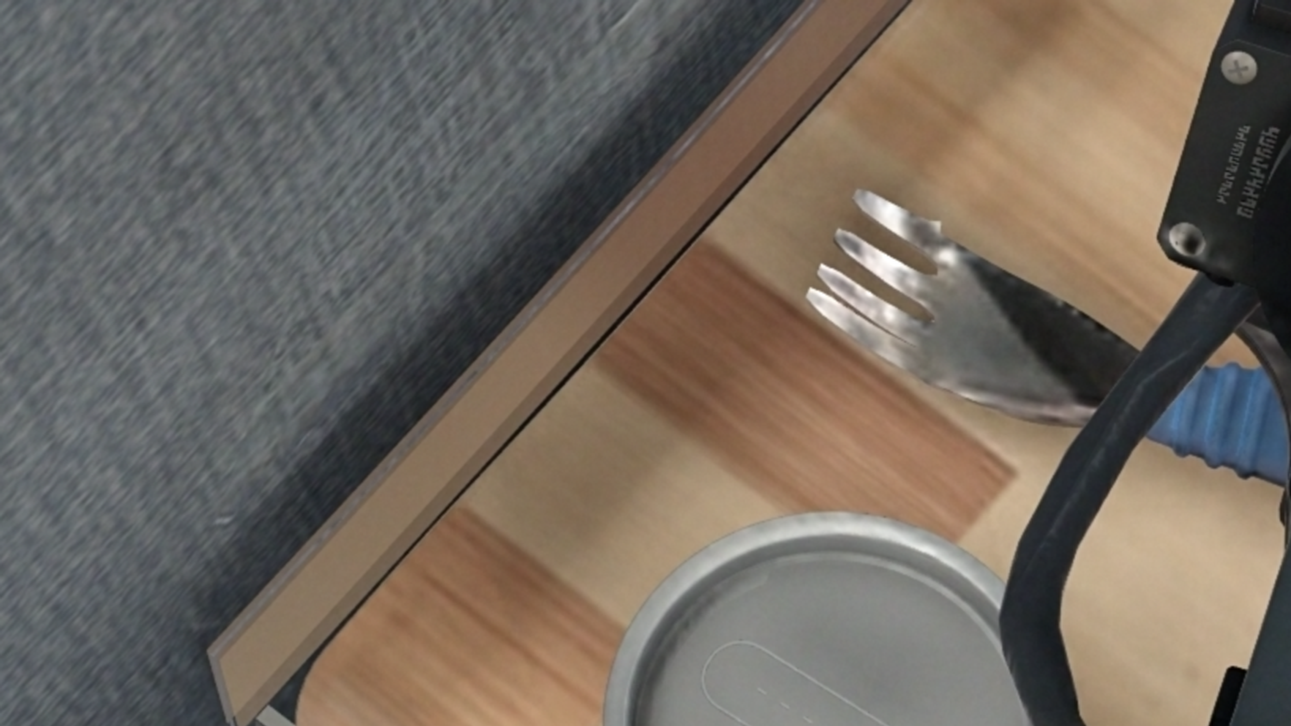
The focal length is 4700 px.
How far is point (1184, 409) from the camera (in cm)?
71.5
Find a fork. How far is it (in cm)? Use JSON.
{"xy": [993, 352], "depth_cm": 73.5}
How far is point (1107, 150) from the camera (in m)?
0.779
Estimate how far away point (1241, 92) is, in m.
0.504
